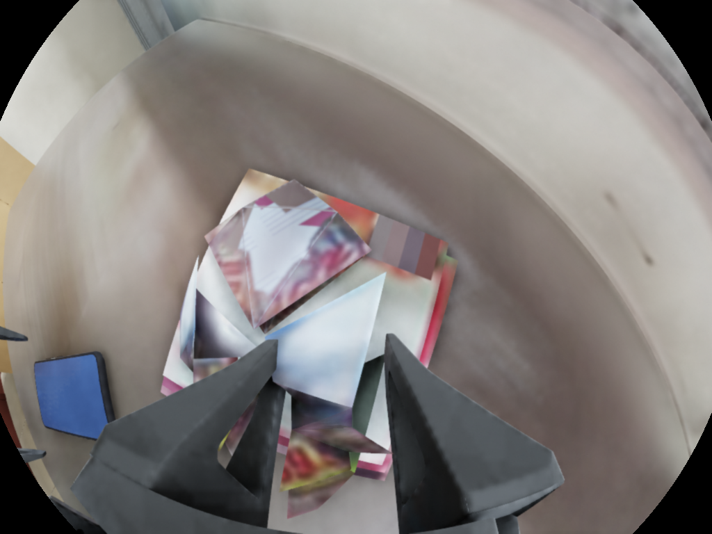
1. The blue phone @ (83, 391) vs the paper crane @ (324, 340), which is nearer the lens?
paper crane
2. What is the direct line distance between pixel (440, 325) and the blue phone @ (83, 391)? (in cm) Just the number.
27.6
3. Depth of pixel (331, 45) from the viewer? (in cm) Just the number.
21.7
